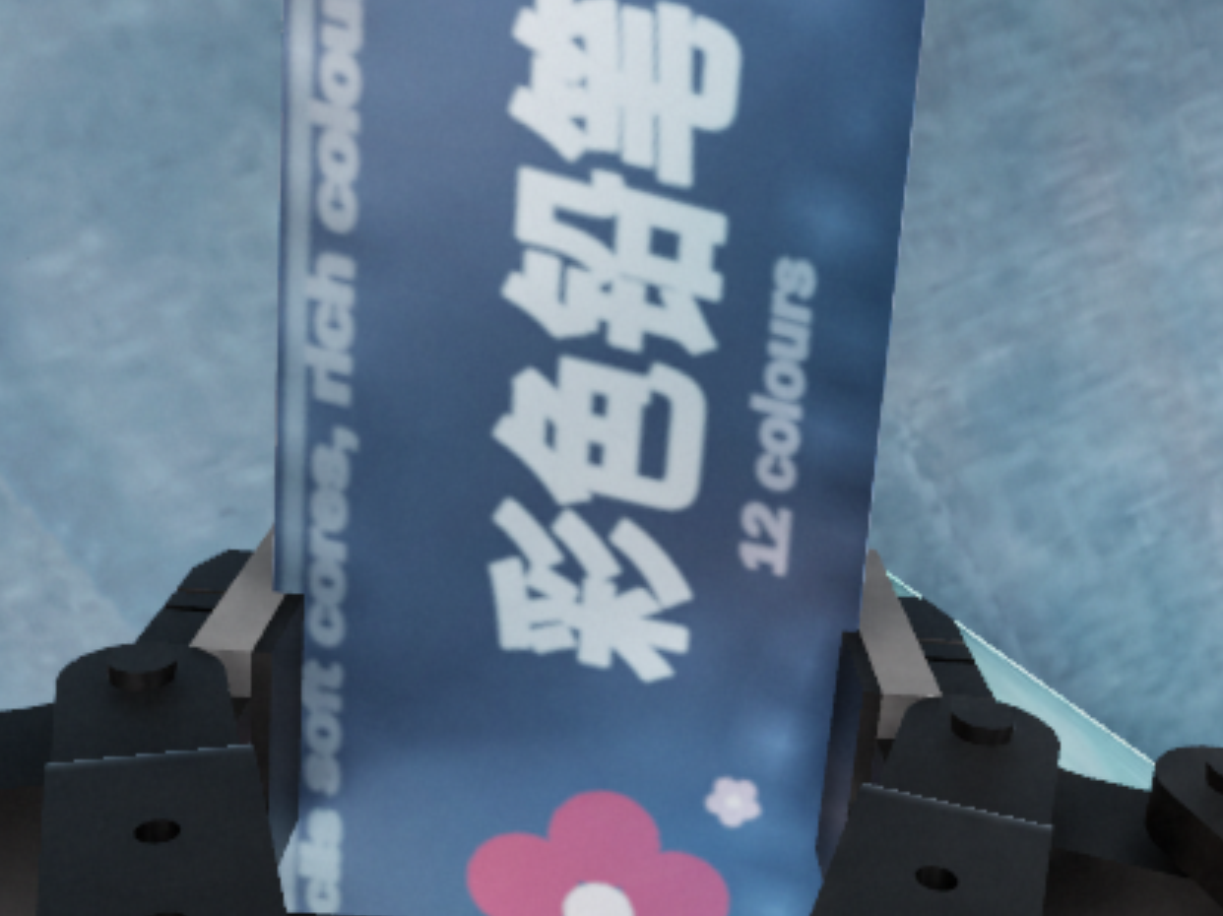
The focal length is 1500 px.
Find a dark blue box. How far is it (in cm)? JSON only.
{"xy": [506, 598], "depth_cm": 13.2}
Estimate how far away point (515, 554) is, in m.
0.131
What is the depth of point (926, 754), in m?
0.110
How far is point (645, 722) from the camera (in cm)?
13.5
